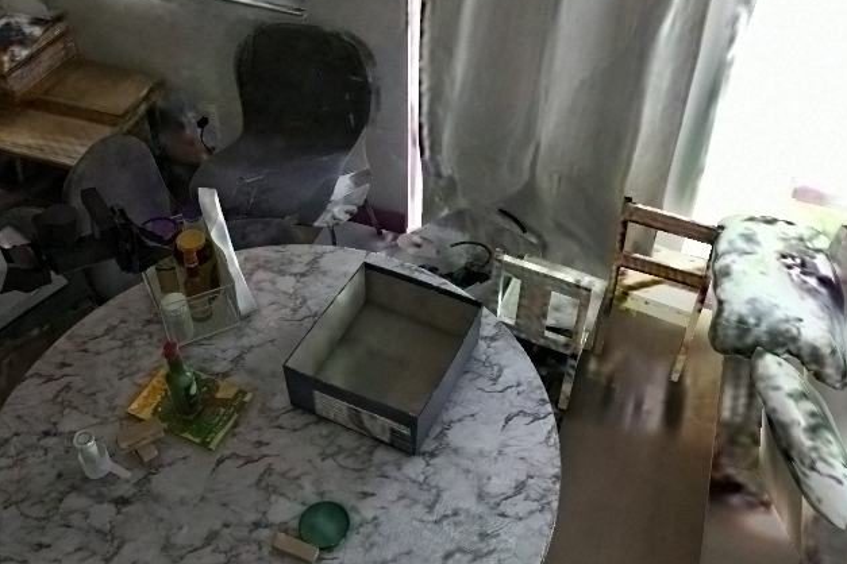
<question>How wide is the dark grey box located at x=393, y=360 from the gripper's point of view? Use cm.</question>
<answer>29 centimetres</answer>
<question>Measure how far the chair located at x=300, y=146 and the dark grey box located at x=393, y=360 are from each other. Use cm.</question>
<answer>117 centimetres</answer>
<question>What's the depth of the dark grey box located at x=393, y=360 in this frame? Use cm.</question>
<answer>176 centimetres</answer>
